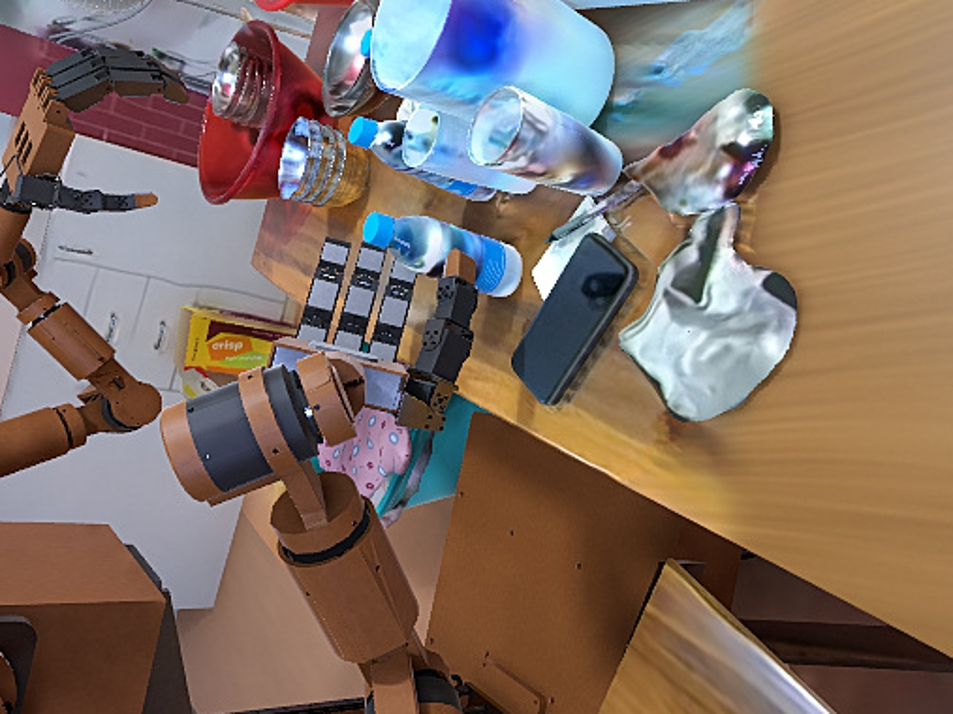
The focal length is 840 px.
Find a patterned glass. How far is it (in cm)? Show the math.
Position in the image: (555, 158)
Endpoints: (473, 114), (612, 184)
Apparent span = sqrt((612 - 473)^2 + (184 - 114)^2) = 156 px
True span ≈ 14.6 cm
Distance = focal length * true span / apparent span = 840 * 14.6 / 156 = 78.6 cm
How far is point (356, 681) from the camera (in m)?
2.41
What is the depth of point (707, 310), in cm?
68.2
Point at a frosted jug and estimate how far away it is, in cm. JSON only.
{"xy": [523, 38], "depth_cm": 75.6}
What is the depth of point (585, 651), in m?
1.31
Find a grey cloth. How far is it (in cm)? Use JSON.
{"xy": [702, 341], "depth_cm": 68.3}
